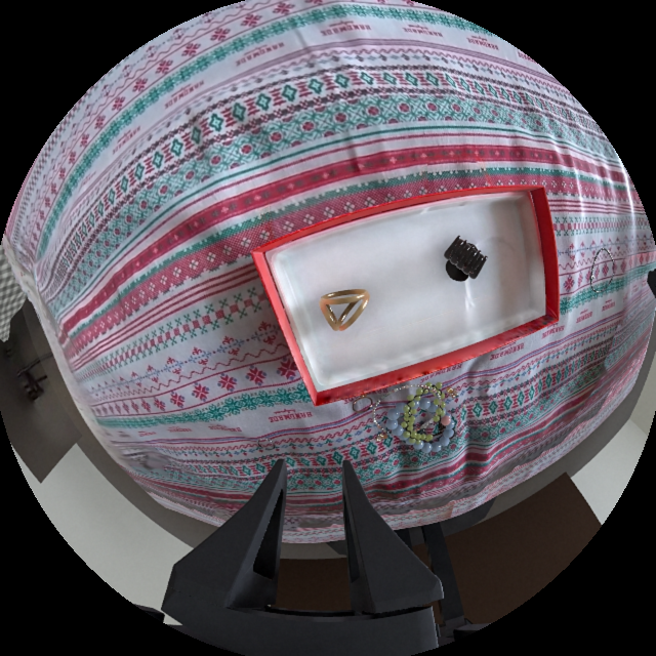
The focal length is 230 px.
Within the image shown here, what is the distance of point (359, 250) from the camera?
12.7cm

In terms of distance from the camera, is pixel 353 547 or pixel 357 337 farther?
pixel 357 337

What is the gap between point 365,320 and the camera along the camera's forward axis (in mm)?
140

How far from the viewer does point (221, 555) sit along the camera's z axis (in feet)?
0.128

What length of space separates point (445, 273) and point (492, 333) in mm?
52

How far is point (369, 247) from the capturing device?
0.126 metres

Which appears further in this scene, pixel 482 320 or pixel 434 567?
pixel 434 567

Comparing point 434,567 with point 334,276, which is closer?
point 334,276

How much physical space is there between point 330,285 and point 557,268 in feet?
0.509

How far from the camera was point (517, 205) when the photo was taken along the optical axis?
10.8cm

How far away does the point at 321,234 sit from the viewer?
0.114 meters

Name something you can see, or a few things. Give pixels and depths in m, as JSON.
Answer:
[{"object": "light blue bead bracelet", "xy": [444, 442], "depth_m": 0.199}, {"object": "light green bead bracelet", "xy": [421, 438], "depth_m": 0.204}, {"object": "red box", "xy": [399, 235], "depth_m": 0.123}]

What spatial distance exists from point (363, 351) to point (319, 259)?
0.206ft

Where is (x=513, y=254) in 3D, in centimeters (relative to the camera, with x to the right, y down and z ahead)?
(12.8, -5.1, 12.0)

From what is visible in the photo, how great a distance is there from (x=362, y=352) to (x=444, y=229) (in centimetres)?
9.3

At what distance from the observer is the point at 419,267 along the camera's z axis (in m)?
0.128

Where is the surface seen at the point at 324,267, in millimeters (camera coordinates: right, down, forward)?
(-2, -35, 131)

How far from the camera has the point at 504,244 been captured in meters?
0.119
